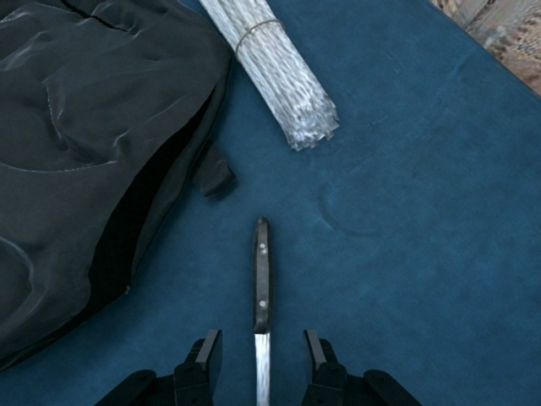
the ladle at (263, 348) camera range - 0.270 m
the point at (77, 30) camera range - 0.314 m
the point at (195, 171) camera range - 0.312 m
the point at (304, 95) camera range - 0.278 m
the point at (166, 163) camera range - 0.319 m
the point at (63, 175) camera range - 0.218 m
